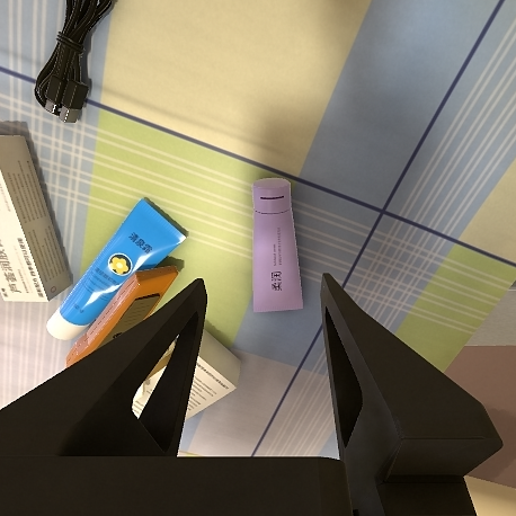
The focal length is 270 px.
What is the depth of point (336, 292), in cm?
10.2
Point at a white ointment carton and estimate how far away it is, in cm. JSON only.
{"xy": [8, 246], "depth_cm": 20.5}
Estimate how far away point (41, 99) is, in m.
0.186
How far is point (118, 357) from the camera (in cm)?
7.1
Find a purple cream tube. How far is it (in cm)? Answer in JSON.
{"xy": [282, 290], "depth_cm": 23.8}
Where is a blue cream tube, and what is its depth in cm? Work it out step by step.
Position in the image: (72, 318)
Edges: (49, 332), (164, 218)
Size in the image = √((164 − 49)² + (332 − 218)²) = 162 px
True size ≈ 14.0 cm
Depth = focal length × true size ÷ size in the image = 270 × 14.0 ÷ 162 = 23.3 cm
